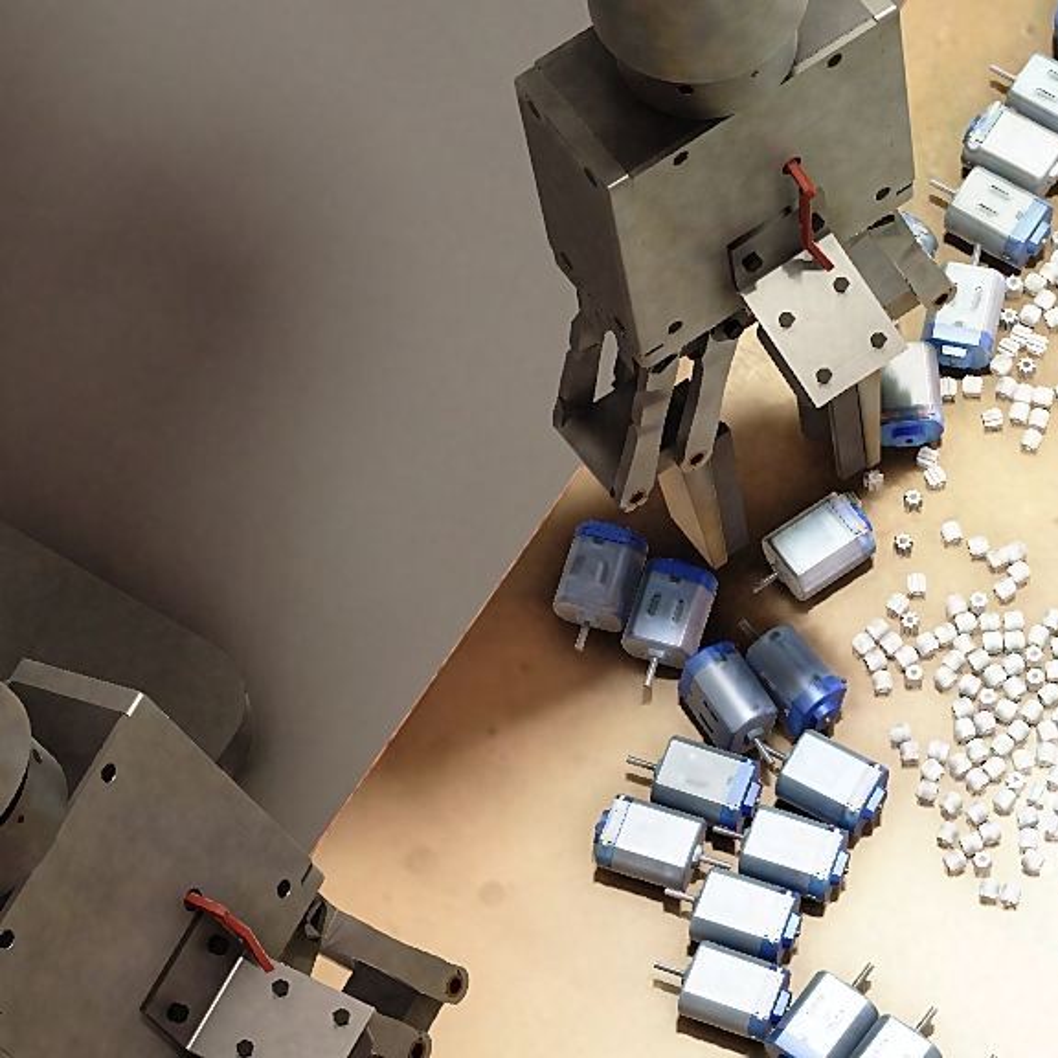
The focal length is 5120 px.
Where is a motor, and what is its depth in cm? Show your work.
Location: (820, 533)
Endpoints: (751, 591), (864, 515)
Size in the image = √((864 − 751)² + (591 − 515)²) = 136 px
Physical size ≈ 3.6 cm
Distance from the camera = focal length × physical size / size in the image = 5120 × 3.6 / 136 = 135.5 cm
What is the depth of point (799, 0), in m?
1.14
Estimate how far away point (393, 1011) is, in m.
1.23
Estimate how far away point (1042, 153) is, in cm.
139.5
